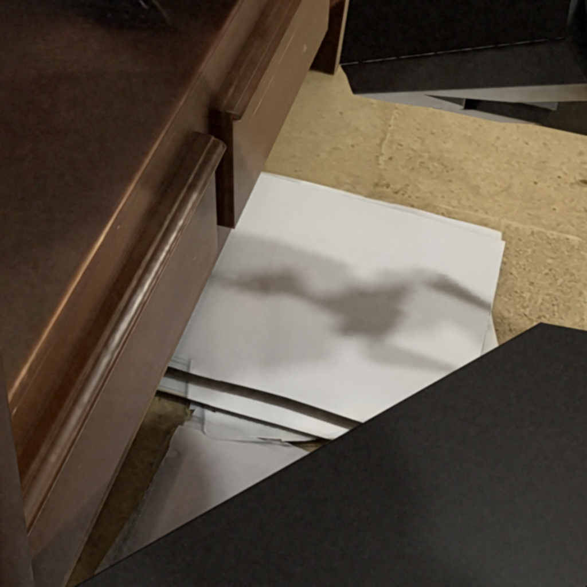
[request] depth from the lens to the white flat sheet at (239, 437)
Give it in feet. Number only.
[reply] 3.5
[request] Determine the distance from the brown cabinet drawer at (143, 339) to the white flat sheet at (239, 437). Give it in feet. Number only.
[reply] 0.7
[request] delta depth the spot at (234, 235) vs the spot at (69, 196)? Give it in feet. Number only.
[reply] 1.2
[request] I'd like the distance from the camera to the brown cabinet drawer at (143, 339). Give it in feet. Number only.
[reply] 3.0
